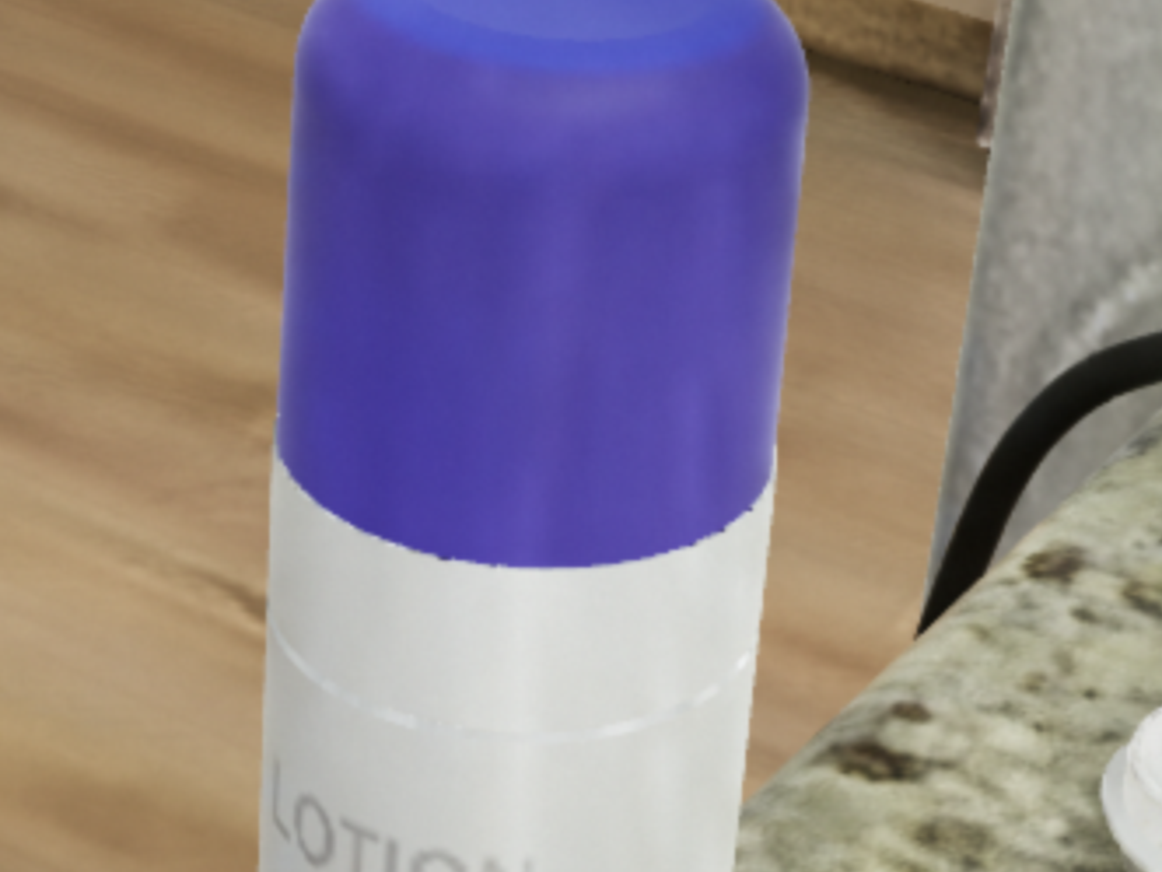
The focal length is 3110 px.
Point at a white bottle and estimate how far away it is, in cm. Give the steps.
Position in the image: (421, 817)
Edge pixels: (262, 714), (748, 738)
Span in pixels = sqrt((748 - 262)**2 + (738 - 714)**2) = 487 px
Physical span ~ 3.5 cm
Distance = focal length * physical span / span in pixels = 3110 * 3.5 / 487 = 22.4 cm
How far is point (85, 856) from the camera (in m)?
1.668
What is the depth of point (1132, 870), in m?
0.325
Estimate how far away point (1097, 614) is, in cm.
37.7
